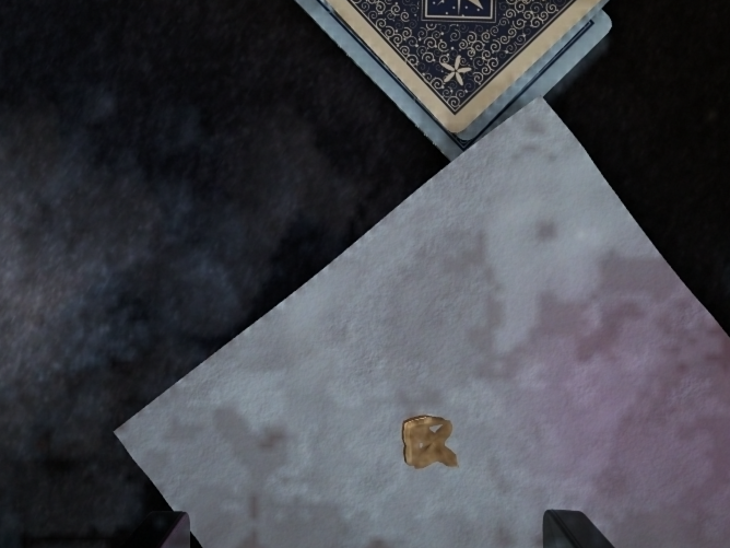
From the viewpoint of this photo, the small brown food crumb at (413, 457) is 25 centimeters away.
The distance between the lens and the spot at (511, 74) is 24 centimeters.
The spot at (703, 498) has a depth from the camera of 25 centimeters.
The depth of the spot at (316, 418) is 25 centimeters.
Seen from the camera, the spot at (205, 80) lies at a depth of 25 centimeters.
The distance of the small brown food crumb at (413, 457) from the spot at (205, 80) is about 13 centimeters.
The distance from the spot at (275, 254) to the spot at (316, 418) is 5 centimeters.
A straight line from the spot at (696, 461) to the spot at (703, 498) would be 1 centimeter long.
